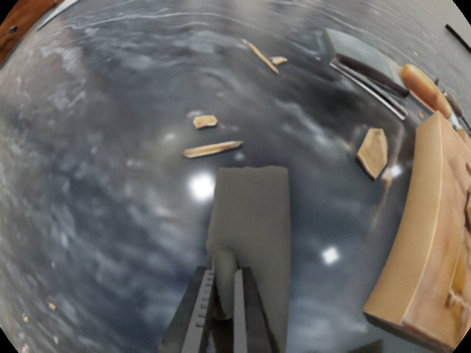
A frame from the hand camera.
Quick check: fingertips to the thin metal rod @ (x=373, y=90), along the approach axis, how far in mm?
64
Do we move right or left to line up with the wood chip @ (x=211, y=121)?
left
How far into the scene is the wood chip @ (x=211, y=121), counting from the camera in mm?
116
